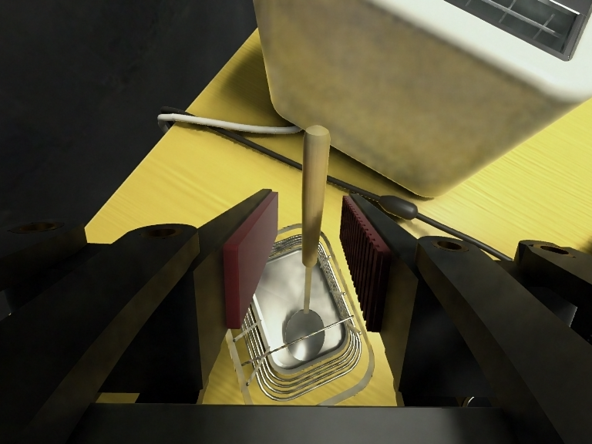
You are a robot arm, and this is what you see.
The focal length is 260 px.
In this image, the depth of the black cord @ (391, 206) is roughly 23.9 cm.
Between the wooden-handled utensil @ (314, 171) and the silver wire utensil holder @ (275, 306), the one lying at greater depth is the silver wire utensil holder.
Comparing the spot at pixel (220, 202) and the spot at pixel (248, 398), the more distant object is the spot at pixel (220, 202).
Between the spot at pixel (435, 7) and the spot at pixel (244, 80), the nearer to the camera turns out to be the spot at pixel (435, 7).
